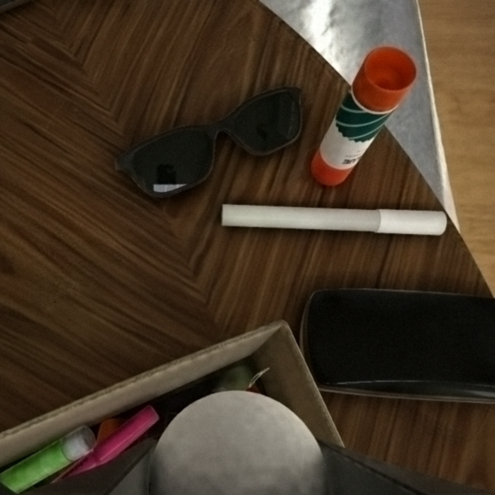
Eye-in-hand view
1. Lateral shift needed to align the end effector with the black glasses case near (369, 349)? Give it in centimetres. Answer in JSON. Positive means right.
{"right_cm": 8.8}
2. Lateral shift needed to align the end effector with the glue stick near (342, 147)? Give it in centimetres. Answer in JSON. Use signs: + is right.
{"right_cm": 7.6}
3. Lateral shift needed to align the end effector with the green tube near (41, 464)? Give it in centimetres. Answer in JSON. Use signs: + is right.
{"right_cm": -8.7}
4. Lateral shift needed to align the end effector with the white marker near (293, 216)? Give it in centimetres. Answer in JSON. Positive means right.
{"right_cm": 5.3}
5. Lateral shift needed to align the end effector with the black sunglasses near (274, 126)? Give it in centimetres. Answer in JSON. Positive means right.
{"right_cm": 4.2}
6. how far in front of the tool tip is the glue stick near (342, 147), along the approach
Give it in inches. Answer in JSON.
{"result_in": 7.5}
